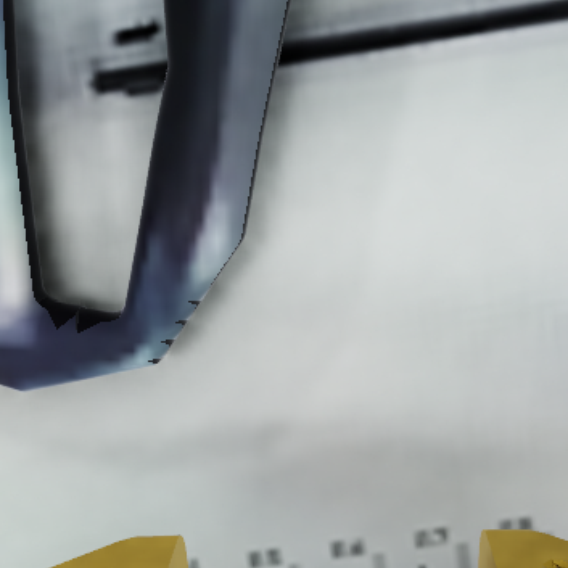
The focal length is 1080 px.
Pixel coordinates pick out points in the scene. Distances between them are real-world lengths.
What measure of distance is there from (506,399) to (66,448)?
54mm

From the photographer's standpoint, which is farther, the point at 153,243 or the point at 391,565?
the point at 391,565

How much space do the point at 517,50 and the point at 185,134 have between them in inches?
1.49

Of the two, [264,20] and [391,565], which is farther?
[391,565]

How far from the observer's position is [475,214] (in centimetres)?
12.3

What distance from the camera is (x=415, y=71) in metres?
0.119

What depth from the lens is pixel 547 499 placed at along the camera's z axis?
0.431 ft

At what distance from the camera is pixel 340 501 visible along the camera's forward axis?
13.2 cm

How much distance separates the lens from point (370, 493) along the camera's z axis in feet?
0.433

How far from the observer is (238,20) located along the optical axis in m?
0.107

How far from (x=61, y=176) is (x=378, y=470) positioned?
52 millimetres

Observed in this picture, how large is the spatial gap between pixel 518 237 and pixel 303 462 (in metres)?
0.038

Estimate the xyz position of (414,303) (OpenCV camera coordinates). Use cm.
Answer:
(1.5, 0.2, 12.6)

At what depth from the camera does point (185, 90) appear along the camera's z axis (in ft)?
0.359

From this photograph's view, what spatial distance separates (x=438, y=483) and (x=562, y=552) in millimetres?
49

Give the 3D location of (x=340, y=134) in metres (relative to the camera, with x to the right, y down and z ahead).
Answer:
(0.006, -0.017, 0.121)

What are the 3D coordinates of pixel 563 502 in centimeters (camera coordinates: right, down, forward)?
(3.4, 2.7, 13.1)

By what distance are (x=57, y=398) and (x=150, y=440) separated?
12mm

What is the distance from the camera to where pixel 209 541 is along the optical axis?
0.441ft

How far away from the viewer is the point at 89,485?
0.437ft
